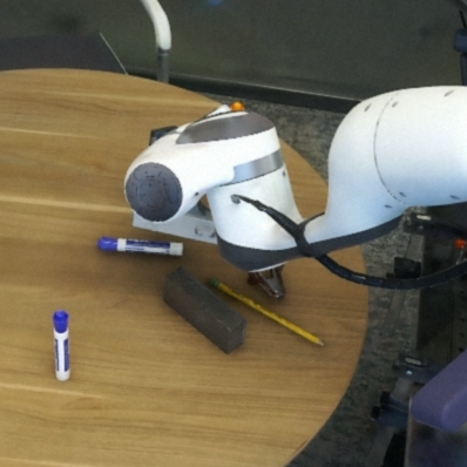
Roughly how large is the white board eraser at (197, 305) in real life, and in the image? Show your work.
True span ~ 13.6 cm
Edges: (164, 277), (243, 343)
Span in pixels = sqrt((243 - 164)**2 + (343 - 277)**2) = 103 px
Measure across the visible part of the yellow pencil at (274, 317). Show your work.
True span ~ 18.7 cm
Edges: (206, 278), (325, 346)
Span in pixels = sqrt((325 - 206)**2 + (346 - 278)**2) = 137 px
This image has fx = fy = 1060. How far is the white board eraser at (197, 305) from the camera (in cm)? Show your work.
Distance from the camera = focal length * true span / span in pixels = 1060 * 13.6 / 103 = 140.0 cm
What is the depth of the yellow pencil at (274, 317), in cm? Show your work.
Distance from the camera = focal length * true span / span in pixels = 1060 * 18.7 / 137 = 144.7 cm
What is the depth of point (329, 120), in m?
2.859
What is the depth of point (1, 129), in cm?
169.8
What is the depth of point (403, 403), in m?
1.315
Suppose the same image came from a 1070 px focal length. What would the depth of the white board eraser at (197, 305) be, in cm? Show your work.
Distance from the camera = focal length * true span / span in pixels = 1070 * 13.6 / 103 = 141.3 cm
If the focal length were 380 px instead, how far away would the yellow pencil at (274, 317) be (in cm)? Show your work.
Distance from the camera = focal length * true span / span in pixels = 380 * 18.7 / 137 = 51.9 cm
